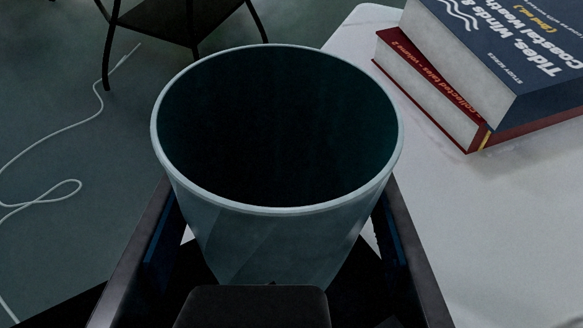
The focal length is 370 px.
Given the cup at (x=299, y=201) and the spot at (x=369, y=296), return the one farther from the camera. The spot at (x=369, y=296)
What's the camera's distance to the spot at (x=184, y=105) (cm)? 14cm
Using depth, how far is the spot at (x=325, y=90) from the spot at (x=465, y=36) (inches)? 10in
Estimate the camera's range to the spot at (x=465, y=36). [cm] 36cm
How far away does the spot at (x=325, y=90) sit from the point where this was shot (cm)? 16cm
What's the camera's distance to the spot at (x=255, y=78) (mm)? 159mm
